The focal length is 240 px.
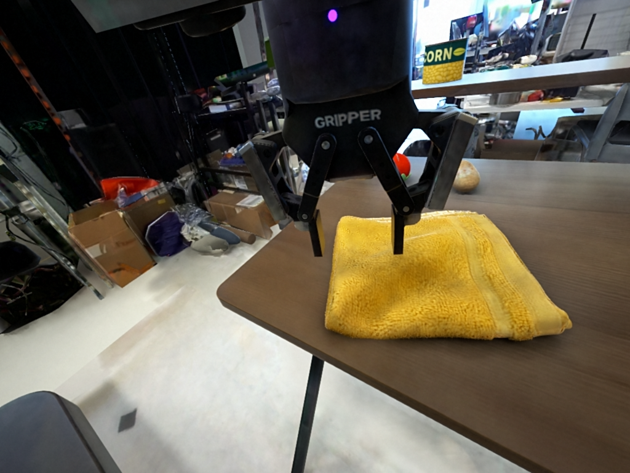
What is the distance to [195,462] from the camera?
0.72m

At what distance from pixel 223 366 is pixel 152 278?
0.84 metres

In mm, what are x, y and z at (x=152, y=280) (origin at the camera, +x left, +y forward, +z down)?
(961, 1443, 260)

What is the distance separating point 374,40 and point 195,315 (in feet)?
4.30

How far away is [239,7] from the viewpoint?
0.234ft

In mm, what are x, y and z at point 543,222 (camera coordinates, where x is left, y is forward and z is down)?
(-265, 283, -17)

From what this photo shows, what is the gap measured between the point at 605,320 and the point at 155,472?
1.07 meters

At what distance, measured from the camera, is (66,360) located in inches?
42.45

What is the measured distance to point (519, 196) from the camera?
0.33 meters

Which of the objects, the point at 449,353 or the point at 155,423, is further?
the point at 155,423

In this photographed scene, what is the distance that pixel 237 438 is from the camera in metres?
0.75

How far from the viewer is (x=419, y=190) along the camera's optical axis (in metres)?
0.17

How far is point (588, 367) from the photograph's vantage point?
0.16 metres

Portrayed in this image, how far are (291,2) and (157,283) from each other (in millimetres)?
1632

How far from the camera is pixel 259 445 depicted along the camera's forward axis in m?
0.73

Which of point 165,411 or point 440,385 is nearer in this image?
point 440,385
